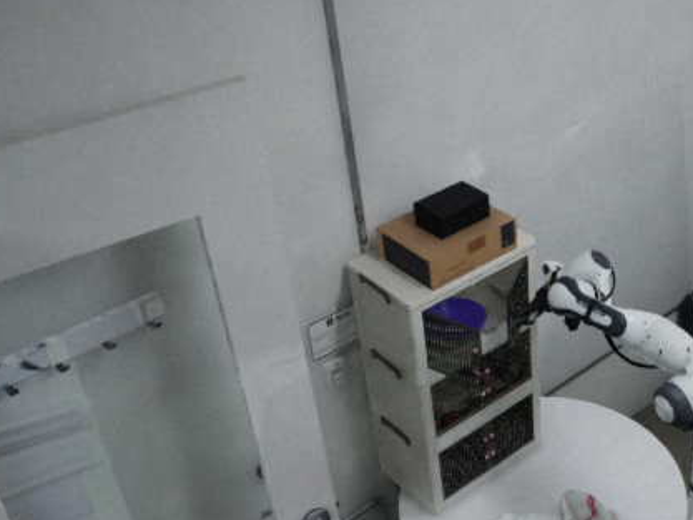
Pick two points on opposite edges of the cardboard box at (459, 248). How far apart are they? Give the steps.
Actual span ≈ 39.0 cm
Edge pixels: (379, 251), (516, 246)
Span in the image = √((516 − 379)² + (251 − 246)²) = 137 px
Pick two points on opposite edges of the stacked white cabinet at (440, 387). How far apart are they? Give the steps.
Actual span ≈ 53.6 cm
Edge pixels: (369, 397), (538, 374)
Span in the image = √((538 − 369)² + (397 − 374)²) = 171 px
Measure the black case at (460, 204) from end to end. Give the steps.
Actual span ≈ 20.5 cm
Edge pixels: (418, 225), (485, 192)
Span in the image = √((485 − 418)² + (225 − 192)²) = 75 px
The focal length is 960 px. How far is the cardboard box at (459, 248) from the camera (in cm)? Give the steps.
Depth = focal length × actual span / span in the image = 960 × 39.0 / 137 = 273.3 cm
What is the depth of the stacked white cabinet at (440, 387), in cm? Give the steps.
Depth = focal length × actual span / span in the image = 960 × 53.6 / 171 = 300.9 cm
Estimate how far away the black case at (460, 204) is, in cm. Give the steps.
Depth = focal length × actual span / span in the image = 960 × 20.5 / 75 = 262.4 cm
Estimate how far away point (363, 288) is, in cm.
271.7
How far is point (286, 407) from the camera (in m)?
2.435
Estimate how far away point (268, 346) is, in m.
2.318
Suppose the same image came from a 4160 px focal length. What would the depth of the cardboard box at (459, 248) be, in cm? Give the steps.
Depth = focal length × actual span / span in the image = 4160 × 39.0 / 137 = 1184.2 cm
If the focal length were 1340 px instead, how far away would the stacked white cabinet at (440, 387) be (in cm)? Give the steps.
Depth = focal length × actual span / span in the image = 1340 × 53.6 / 171 = 420.0 cm
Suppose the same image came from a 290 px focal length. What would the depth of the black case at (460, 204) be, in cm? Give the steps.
Depth = focal length × actual span / span in the image = 290 × 20.5 / 75 = 79.3 cm
